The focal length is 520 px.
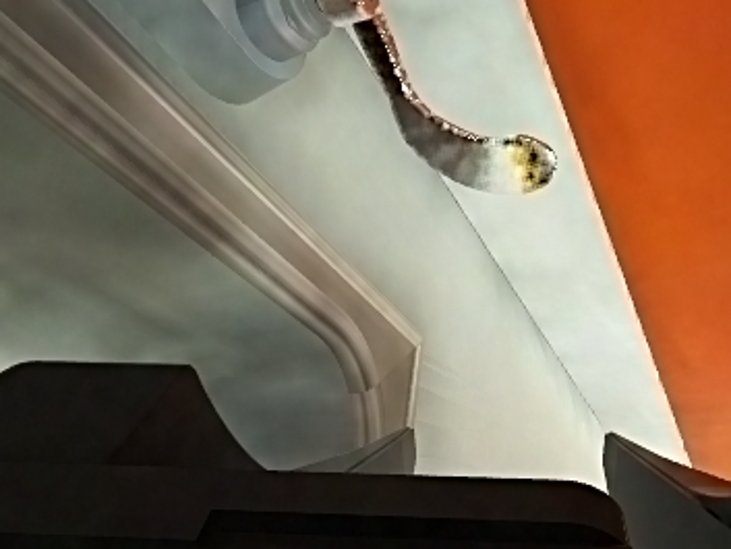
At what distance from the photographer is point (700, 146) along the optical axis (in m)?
0.32

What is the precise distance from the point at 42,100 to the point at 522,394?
419mm

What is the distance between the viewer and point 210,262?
8.16 inches

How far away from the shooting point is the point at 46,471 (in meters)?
0.05

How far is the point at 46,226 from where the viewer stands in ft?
0.66

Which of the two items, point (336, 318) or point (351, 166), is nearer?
point (336, 318)

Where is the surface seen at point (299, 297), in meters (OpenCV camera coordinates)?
(-0.022, 0.004, 0.225)

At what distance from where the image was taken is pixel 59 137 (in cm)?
16.1

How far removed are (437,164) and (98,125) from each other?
0.12 m

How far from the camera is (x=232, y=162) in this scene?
0.652 feet

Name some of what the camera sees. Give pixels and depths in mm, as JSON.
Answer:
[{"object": "faucet handle", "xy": [510, 156], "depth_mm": 200}]

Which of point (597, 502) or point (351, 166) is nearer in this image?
point (597, 502)

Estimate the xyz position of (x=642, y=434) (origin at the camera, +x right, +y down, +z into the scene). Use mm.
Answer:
(432, 232, 790)

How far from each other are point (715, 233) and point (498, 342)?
0.698 feet

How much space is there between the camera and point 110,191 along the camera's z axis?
0.588 feet

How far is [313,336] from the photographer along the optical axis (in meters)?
0.25

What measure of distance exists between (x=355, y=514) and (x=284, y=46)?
17.4 cm
